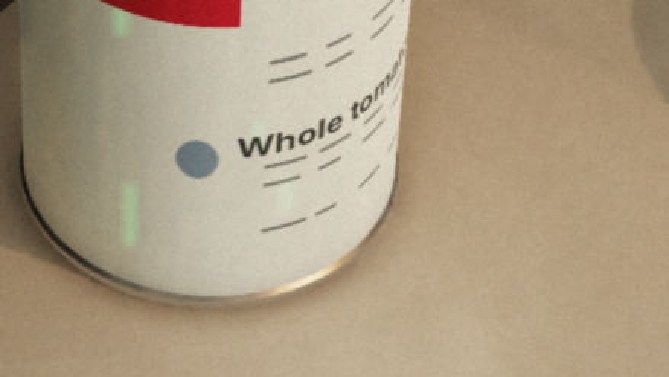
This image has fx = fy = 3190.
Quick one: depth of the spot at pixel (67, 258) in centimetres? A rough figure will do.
62

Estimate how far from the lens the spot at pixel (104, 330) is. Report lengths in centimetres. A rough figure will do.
61

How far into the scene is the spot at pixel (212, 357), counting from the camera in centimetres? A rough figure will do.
61

